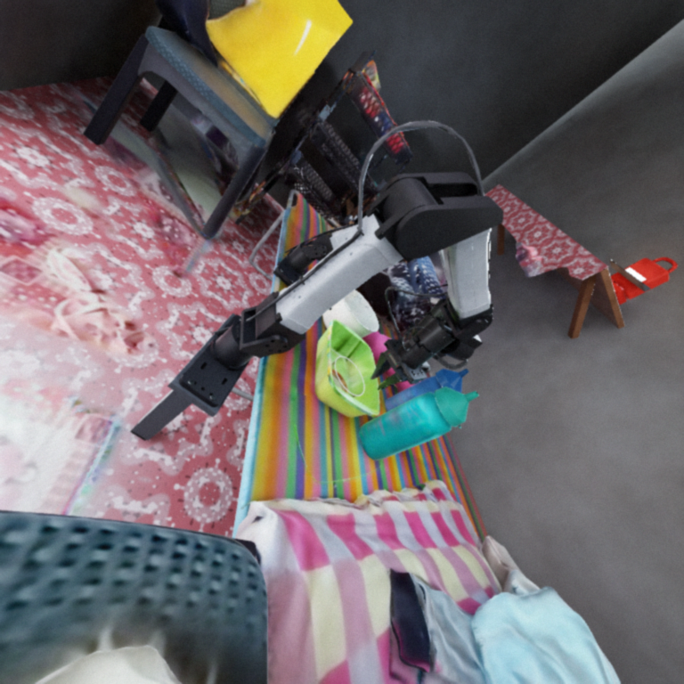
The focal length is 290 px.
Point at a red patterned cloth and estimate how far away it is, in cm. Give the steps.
Pixel: (535, 244)
Edges: (520, 266), (551, 223)
Apparent size = √((551 − 520)² + (266 − 223)²) = 53 px
True size ≈ 18.7 cm
Depth = focal length × true size / apparent size = 290 × 18.7 / 53 = 102.3 cm
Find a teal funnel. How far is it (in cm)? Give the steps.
Pixel: (451, 405)
Edges: (451, 425), (456, 391)
Apparent size = √((456 − 451)² + (425 − 391)²) = 34 px
True size ≈ 7.2 cm
Depth = focal length × true size / apparent size = 290 × 7.2 / 34 = 61.4 cm
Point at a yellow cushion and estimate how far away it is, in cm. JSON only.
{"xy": [256, 35], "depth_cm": 105.3}
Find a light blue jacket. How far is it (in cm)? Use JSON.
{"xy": [523, 638], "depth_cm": 46.5}
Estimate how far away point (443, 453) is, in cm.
106.6
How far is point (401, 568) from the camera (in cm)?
50.0
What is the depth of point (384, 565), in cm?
47.4
